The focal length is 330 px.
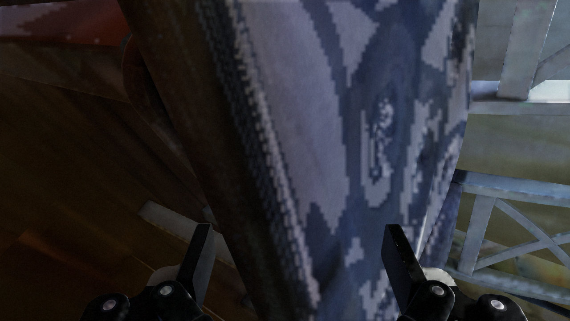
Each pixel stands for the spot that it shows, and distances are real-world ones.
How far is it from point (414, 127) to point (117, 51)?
0.660 ft

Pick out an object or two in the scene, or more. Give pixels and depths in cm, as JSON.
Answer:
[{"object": "white chair", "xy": [516, 285], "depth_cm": 89.9}]

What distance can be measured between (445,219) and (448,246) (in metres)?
0.148

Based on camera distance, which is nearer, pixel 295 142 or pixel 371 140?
pixel 295 142

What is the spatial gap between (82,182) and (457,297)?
57.5 cm

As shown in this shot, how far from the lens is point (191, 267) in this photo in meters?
0.135

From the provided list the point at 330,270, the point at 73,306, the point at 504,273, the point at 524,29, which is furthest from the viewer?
the point at 504,273

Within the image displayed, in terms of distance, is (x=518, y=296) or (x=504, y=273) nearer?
(x=504, y=273)

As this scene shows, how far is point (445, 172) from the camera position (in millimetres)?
424

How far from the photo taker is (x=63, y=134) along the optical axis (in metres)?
0.499

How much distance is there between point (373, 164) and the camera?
0.187 metres

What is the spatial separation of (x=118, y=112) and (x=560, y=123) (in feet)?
3.186

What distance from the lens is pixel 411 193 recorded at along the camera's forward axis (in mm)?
288

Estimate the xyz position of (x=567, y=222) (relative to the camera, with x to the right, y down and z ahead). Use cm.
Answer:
(88.3, 19.4, 103.0)

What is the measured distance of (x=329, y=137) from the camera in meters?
0.129

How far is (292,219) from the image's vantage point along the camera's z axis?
0.123 metres

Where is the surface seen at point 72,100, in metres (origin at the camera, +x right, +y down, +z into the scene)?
(-0.320, -0.090, 0.498)

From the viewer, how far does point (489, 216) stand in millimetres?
811
